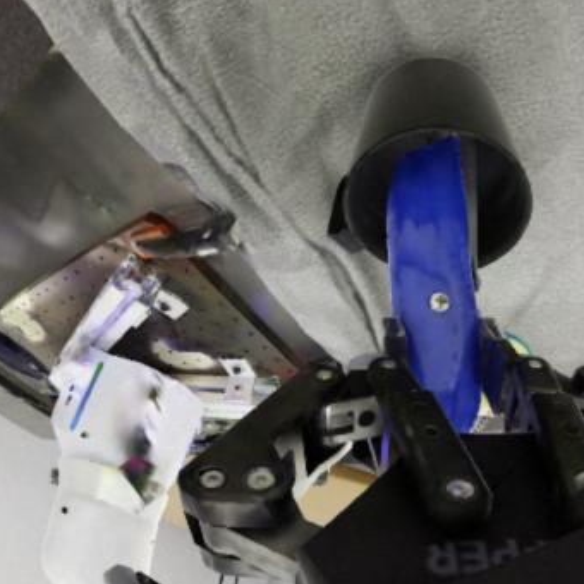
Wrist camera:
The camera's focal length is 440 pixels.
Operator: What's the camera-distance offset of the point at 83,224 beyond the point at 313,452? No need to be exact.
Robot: 27 cm.
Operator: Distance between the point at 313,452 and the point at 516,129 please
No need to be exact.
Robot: 23 cm.
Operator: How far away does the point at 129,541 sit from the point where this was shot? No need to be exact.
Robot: 34 cm.
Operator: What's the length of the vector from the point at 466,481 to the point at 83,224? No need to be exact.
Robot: 41 cm.
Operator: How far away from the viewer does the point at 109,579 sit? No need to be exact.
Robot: 5 cm.
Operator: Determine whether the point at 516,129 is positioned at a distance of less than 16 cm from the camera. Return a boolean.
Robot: False
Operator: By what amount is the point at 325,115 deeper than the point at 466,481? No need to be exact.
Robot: 19 cm.
